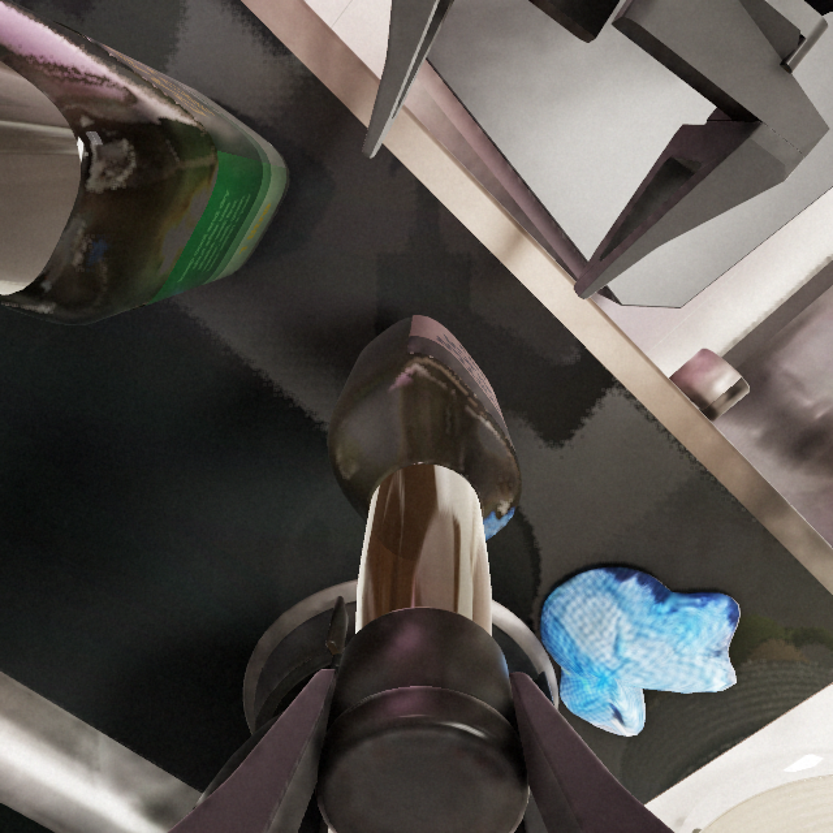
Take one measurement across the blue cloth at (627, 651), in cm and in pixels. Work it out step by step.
Actual span: about 12.4 cm
Opposite edges: (544, 647), (728, 658)
Apparent span = sqrt((728 - 544)^2 + (658 - 647)^2) = 184 px
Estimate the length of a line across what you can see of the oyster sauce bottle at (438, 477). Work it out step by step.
Actual span: about 5.6 cm
Opposite edges: (342, 492), (519, 465)
Apparent span = sqrt((519 - 342)^2 + (492 - 465)^2) = 179 px
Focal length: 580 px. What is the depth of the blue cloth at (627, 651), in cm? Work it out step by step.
Distance from the camera = focal length * actual span / apparent span = 580 * 12.4 / 184 = 39.1 cm
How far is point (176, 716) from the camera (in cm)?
41.5
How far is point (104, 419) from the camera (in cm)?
33.6
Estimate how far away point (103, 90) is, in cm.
13.9
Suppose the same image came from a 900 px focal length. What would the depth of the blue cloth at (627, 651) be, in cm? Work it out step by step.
Distance from the camera = focal length * actual span / apparent span = 900 * 12.4 / 184 = 60.7 cm
